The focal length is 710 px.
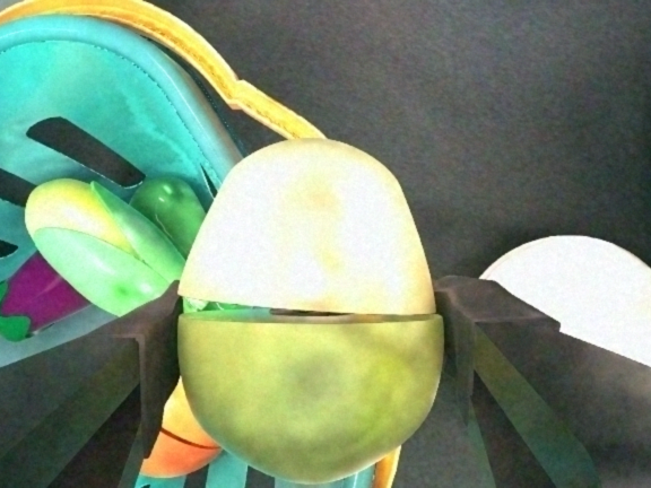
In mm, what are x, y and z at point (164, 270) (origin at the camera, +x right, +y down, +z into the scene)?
(-61, 10, 269)

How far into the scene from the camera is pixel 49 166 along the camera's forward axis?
270 mm

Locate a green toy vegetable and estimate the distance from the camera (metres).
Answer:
[98,235], 0.264 metres

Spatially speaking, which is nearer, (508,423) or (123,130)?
(508,423)

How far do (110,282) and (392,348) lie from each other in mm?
173

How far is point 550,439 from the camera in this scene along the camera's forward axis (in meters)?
0.082

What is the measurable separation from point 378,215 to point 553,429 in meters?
0.051

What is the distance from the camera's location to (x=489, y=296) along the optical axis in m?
0.123

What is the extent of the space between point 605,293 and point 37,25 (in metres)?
0.242

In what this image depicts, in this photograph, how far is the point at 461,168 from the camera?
0.317 m

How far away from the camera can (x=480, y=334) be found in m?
0.112

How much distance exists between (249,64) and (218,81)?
12.2cm

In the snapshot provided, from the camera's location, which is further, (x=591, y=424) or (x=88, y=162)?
(x=88, y=162)

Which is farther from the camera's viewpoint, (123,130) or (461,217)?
(461,217)

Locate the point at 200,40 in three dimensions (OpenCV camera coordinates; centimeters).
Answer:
(-3.5, -5.8, 20.2)

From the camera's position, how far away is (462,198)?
1.041ft

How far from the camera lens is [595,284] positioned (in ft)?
1.002

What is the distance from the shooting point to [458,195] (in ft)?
1.041
